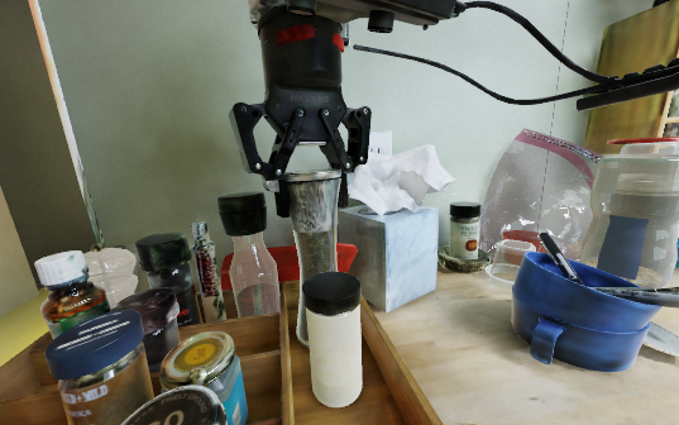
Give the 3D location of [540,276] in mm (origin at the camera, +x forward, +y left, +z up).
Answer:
(274, -206, -66)

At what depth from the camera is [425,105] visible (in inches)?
18.10

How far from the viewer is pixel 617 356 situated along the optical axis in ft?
0.816

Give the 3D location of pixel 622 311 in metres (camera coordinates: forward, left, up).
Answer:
(0.237, -0.247, -0.087)

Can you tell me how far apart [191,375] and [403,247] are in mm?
276

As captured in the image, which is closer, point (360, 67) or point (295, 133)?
point (295, 133)

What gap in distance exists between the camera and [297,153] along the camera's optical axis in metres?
0.423

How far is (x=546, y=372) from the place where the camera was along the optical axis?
0.849 feet

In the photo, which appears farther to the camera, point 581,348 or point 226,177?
point 226,177

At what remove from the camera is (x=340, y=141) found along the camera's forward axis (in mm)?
252

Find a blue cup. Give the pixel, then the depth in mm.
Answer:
(541, 286), 272 mm

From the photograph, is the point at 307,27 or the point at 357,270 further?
the point at 357,270

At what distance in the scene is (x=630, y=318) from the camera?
238 millimetres

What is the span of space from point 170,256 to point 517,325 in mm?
403

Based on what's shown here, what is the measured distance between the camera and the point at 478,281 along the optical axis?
434mm

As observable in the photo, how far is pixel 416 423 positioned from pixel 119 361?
20.8 cm

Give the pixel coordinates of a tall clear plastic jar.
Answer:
[621,195]

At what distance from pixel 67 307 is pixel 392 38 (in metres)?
0.527

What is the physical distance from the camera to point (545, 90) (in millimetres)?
510
